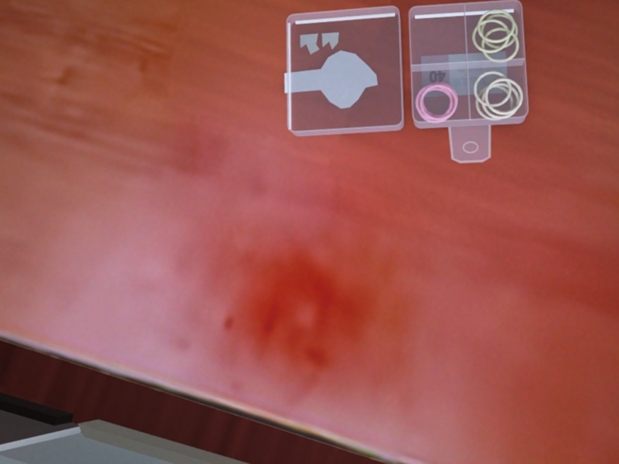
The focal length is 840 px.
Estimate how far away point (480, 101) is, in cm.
45.6
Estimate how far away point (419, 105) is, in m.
0.464
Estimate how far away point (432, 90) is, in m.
0.465
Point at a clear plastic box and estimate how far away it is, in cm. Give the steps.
Pixel: (349, 87)
Opposite edges: (340, 9), (347, 133)
Apparent size = √((347 - 340)² + (133 - 9)²) = 124 px
Physical size ≈ 7.3 cm
Depth = focal length · physical size / apparent size = 840 · 7.3 / 124 = 49.5 cm
